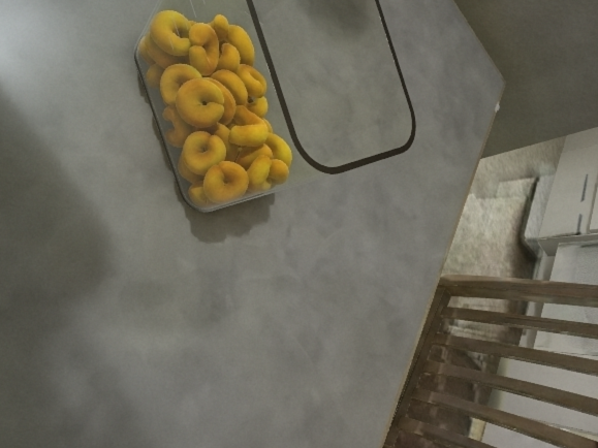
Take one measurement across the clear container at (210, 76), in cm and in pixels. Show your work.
True size ~ 17.2 cm
Edges: (149, 104), (388, 29)
Size in the image = sqrt((388 - 149)**2 + (104 - 29)**2) = 250 px
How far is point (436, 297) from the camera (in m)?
0.883
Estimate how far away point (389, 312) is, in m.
0.437
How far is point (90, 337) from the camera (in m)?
0.273
